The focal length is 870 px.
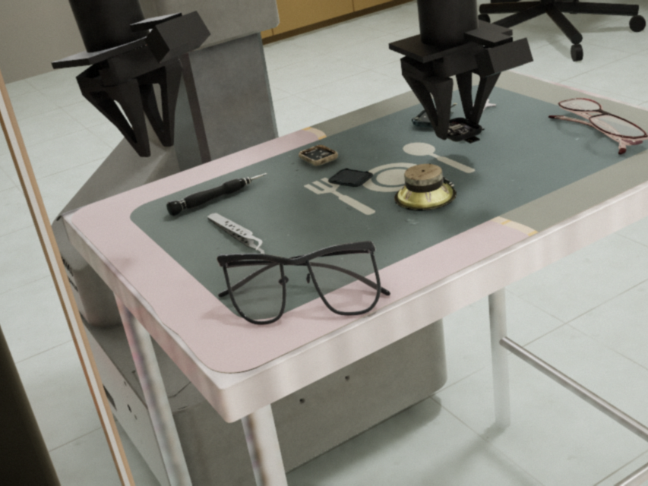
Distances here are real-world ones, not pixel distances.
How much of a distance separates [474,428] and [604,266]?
557mm

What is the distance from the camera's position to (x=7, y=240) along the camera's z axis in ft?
7.509

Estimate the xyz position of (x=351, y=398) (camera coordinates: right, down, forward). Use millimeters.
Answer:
(42, 238, 1326)

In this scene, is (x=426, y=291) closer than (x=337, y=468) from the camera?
Yes

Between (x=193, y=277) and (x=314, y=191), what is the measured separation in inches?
7.13

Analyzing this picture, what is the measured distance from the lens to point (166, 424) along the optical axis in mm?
1038

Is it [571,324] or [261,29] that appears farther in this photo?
[571,324]

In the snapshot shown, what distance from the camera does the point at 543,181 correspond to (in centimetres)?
83.6

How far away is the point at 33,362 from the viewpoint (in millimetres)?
1760

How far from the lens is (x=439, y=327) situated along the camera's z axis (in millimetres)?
1382

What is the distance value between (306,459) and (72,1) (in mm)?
818

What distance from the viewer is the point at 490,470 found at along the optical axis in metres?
1.323

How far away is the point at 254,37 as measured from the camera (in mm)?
1170

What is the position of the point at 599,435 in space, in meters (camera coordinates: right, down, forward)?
(0.431, 0.302, 1.356)

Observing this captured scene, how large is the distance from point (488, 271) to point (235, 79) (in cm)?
57.7

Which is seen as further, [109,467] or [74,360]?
[74,360]

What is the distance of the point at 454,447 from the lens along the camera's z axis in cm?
137.8

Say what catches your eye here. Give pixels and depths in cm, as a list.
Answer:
- black watch cover [346,178]: 89.8 cm
- curved metal tweezers [219,222]: 84.3 cm
- black eyeglasses [347,283]: 68.3 cm
- black precision screwdriver [232,185]: 90.3 cm
- red eyeglasses [635,134]: 86.3 cm
- round gold component [428,196]: 81.7 cm
